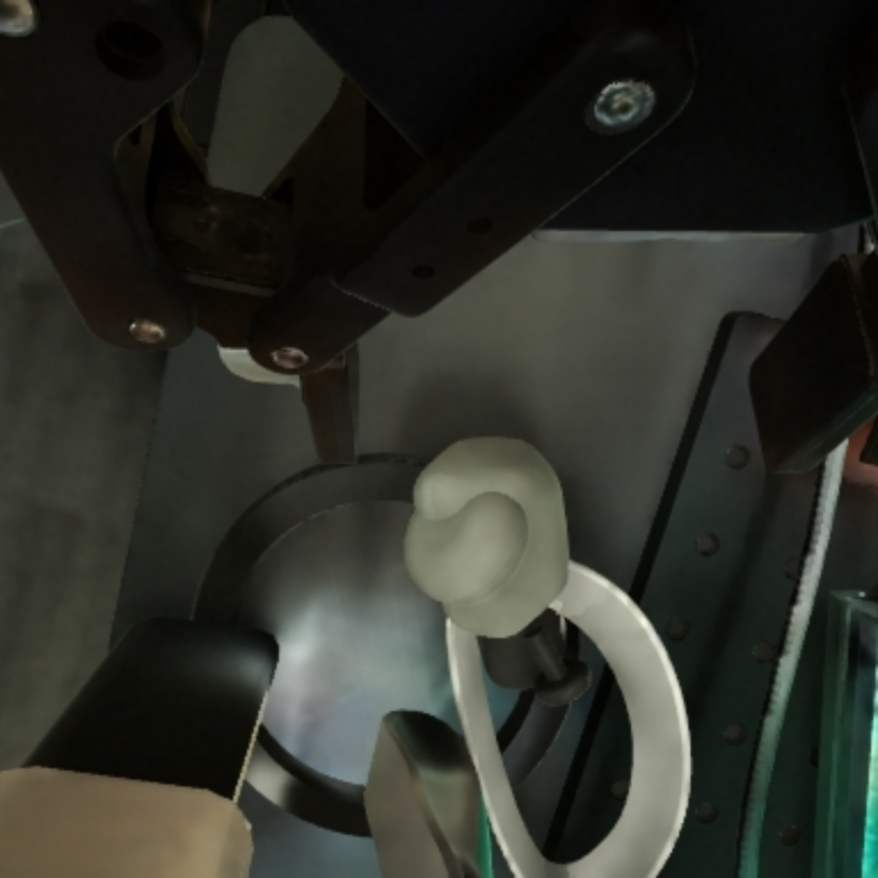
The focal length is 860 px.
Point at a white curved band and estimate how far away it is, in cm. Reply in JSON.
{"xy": [497, 561], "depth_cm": 18.6}
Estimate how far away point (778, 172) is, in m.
0.086
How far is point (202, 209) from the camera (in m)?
0.115
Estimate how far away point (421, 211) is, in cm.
8.4
